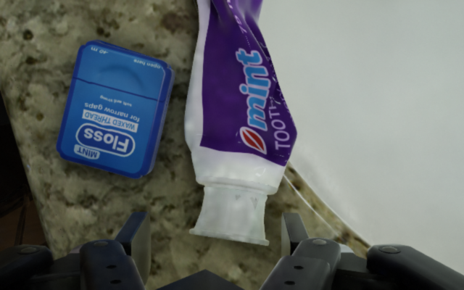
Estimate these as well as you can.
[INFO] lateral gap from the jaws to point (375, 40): 4 inches right.
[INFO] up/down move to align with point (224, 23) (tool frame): Move the gripper 3 inches up.
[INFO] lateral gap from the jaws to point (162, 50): 1 inch left.
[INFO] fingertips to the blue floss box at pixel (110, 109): 3 inches.
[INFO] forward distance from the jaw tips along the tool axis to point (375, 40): 6 inches.
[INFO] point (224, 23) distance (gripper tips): 3 inches.
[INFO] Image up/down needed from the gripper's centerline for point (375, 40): Up.
